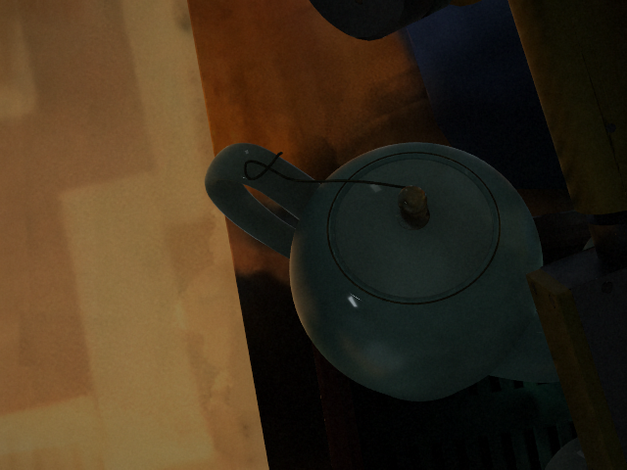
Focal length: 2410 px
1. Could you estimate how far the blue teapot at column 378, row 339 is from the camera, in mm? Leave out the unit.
992
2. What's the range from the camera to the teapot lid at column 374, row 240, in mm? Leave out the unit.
992
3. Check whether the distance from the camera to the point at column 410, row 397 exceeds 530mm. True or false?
True.
